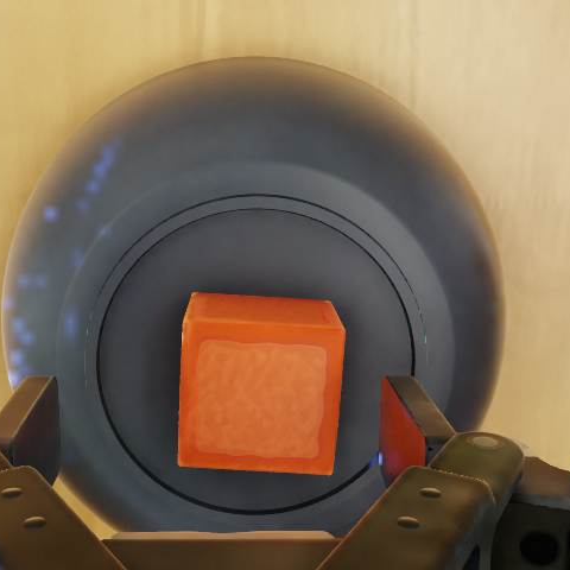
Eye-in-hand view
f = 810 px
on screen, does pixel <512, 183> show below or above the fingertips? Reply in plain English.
Pixel <512, 183> appears above the fingertips in the frame.
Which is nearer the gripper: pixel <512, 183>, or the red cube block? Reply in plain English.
That's the red cube block.
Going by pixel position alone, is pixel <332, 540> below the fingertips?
Yes.
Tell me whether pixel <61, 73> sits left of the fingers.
yes
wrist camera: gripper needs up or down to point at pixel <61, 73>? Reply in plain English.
Direction: up.
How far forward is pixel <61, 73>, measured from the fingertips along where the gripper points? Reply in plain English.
0.10 m from the fingertips.
